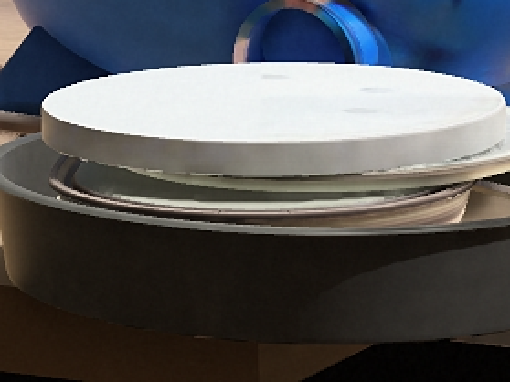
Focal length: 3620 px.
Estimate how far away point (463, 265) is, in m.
1.053
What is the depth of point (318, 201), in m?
1.078
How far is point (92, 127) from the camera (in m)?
1.103
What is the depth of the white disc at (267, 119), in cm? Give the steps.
Actual size: about 14.3 cm
Edges: (42, 119), (505, 119)
Apparent size = 505 - 42 = 463 px
Distance = focal length * actual size / apparent size = 3620 * 14.3 / 463 = 111.8 cm
